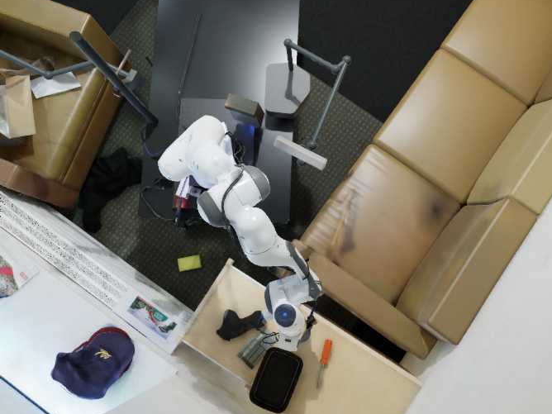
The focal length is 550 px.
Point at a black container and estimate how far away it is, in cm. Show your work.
Pixel: (271, 392)
Edges: (257, 372), (294, 387)
Span in pixels = sqrt((294 - 257)**2 + (387 - 372)**2) = 40 px
Physical span ~ 15.2 cm
Distance from the camera = focal length * physical span / span in pixels = 550 * 15.2 / 40 = 209.0 cm
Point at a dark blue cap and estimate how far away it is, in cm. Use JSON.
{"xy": [98, 366], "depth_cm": 192.6}
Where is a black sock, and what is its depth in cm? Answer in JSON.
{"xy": [233, 324], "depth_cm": 208.5}
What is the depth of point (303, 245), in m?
2.203
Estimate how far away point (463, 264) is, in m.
2.032
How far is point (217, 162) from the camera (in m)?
1.557
